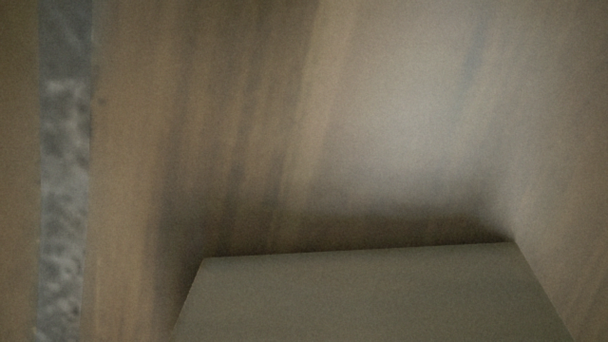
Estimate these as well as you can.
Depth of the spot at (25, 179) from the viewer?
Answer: Around 0.190 m
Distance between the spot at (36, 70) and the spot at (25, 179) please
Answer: Around 0.039 m
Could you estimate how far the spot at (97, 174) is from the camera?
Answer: Around 0.188 m
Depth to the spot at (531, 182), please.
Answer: Around 0.181 m
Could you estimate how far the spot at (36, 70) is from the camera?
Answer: Around 0.175 m
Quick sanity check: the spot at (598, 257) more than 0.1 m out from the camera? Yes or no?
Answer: Yes
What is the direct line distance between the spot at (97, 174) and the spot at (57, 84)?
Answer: Around 0.032 m
